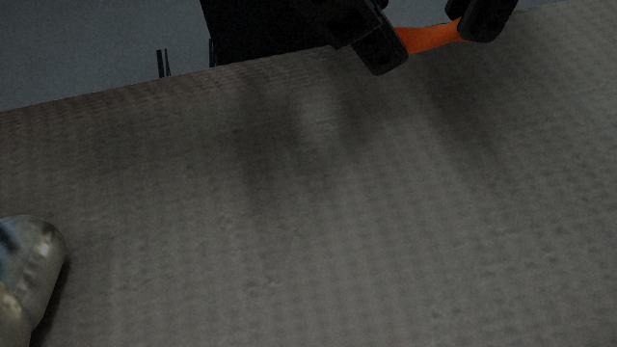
what is distance of point (278, 77) to the camera
(in centimeters) Tell me briefly.
It's roughly 41.1 centimeters from the lens.
Is point (53, 282) less than 14 centimeters away from where the picture was taken?
no
Identify whichever of point (312, 36) and point (252, 226) lies farther from the camera. Tell me briefly.
That's point (312, 36).
Is point (164, 110) nearer the camera than point (282, 271) is?
no
Depth estimate for point (429, 216), please. (in centimeters) Tell me briefly.
I'd say 32.0 centimeters.
How far are point (53, 282) and point (252, 226) from each other? (in centimeters) Tell me briefly.
Estimated: 11.0 centimeters.
